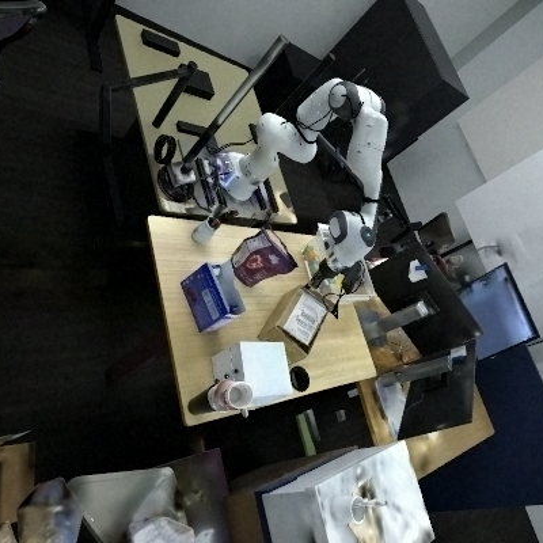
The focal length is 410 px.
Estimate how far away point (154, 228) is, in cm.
135.1
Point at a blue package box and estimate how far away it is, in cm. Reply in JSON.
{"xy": [207, 280], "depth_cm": 123.9}
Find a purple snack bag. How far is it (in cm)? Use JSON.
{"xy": [253, 265], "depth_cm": 145.0}
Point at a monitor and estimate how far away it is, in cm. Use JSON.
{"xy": [436, 302], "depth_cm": 189.8}
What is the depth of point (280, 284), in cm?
163.9
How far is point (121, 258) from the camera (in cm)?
216.0
